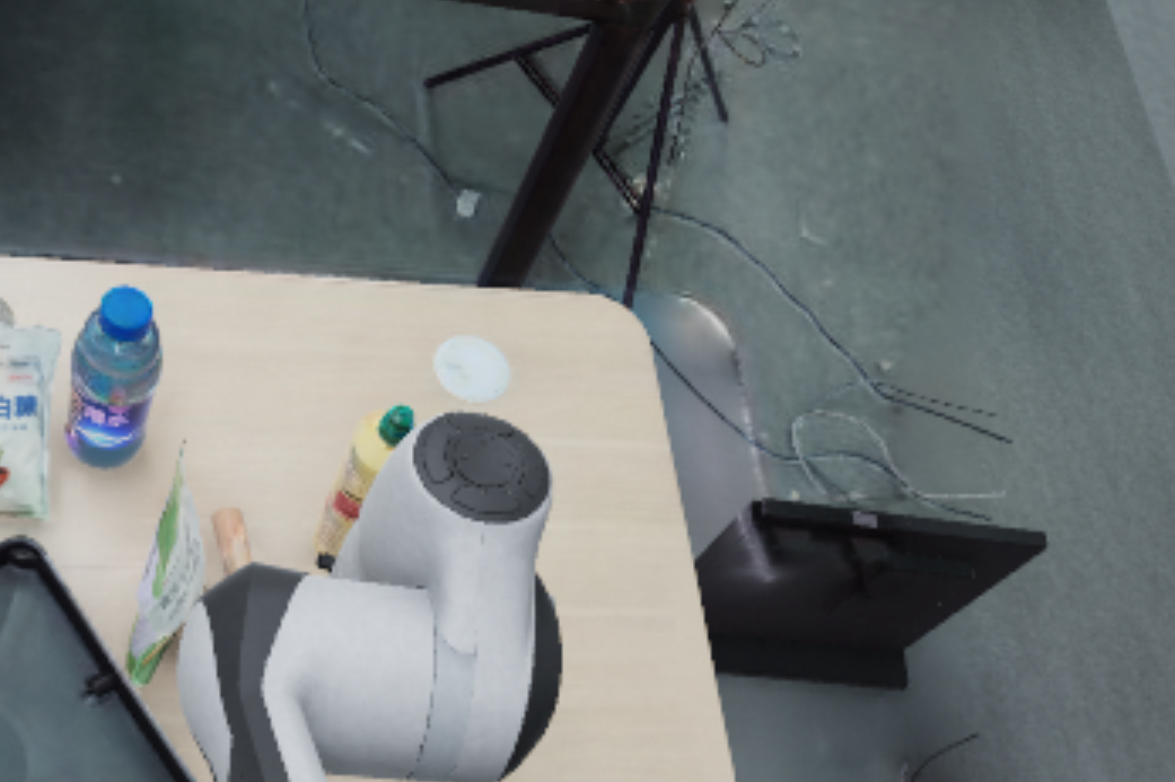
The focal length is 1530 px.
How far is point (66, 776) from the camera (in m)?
1.214
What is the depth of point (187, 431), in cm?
137.7
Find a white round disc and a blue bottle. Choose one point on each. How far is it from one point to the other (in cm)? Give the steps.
White round disc: pixel (465, 374), depth ≈ 148.6 cm
Blue bottle: pixel (93, 418), depth ≈ 125.9 cm
Difference across the image ≈ 31.2 cm
Depth difference = 148.6 - 125.9 = 22.7 cm
Straight-line distance = sqrt(difference across the image^2 + depth difference^2) = sqrt(31.2^2 + 22.7^2) = 38.6 cm
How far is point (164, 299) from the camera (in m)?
1.428
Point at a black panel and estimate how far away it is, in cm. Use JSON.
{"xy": [865, 577], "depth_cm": 209.0}
